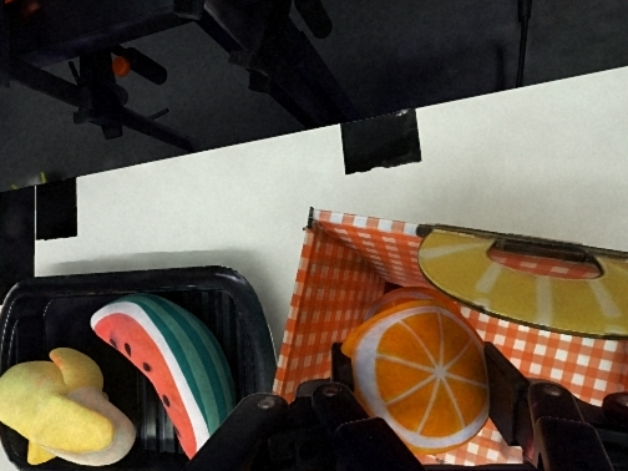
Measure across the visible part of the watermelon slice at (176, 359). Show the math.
Physical size ≈ 4.7 cm
Endpoints: (150, 379), (211, 334)
Apparent size = sqrt((211 - 150)^2 + (379 - 334)^2) = 76 px
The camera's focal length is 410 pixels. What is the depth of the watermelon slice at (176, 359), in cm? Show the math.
Distance = focal length * physical size / apparent size = 410 * 4.7 / 76 = 25.4 cm
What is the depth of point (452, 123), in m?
0.251
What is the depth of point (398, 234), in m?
0.161
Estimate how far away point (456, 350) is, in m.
0.145
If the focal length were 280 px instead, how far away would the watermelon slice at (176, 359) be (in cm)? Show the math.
Distance = focal length * physical size / apparent size = 280 * 4.7 / 76 = 17.3 cm
